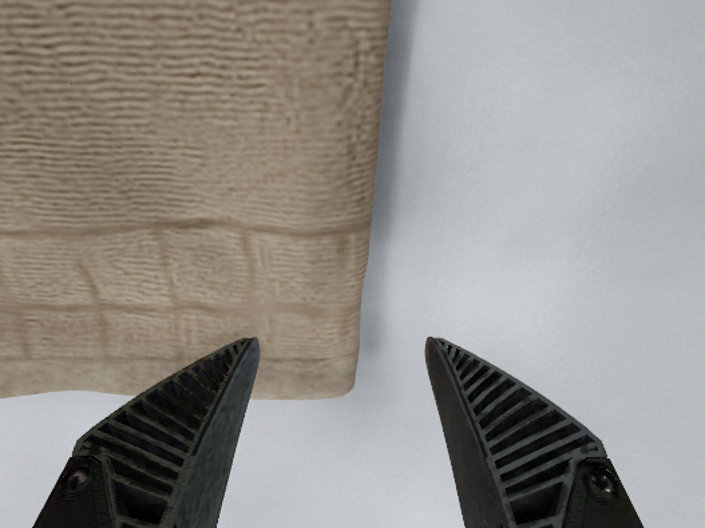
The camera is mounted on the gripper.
The camera is separated from the surface at <649, 376> by 19.1 centimeters.
The surface at <625, 207> lies at a distance from the surface at <101, 368> of about 18.8 centimeters.
Measured point to point, the surface at <109, 269> and the surface at <649, 376> are 21.0 centimeters apart.
The nearer to the camera, of the surface at <625, 207> and the surface at <142, 468>, is the surface at <142, 468>.
In camera coordinates, the surface at <109, 269> has a depth of 15.4 centimeters.
Looking through the camera, the surface at <384, 264> is about 16.2 centimeters away.
From the viewpoint of this photo, the surface at <101, 368> is 16.8 centimeters away.
